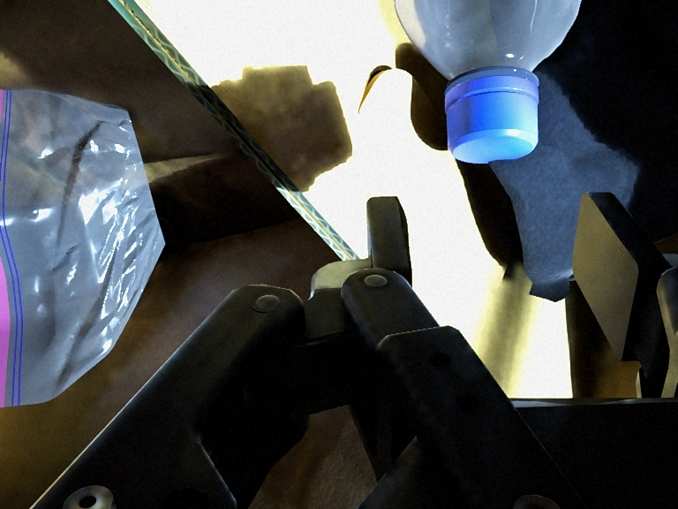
Q1. How far apart are pixel [528, 444] and pixel [152, 400] in real space, point to point (metres)? Tell me briefly.
A1. Somewhere around 0.049 m.

Q2. Could you figure out which of pixel [370, 97] and pixel [528, 444] is farther away? Tell me briefly.
A2. Looks like pixel [370, 97].

Q3. Quick one: depth of pixel [152, 400] (metres)? Tell me briefly.
A3. 0.095 m, roughly.

Q4. distance pixel [370, 97] and pixel [133, 9]
[metres] Tell me briefly.
A4. 0.092 m

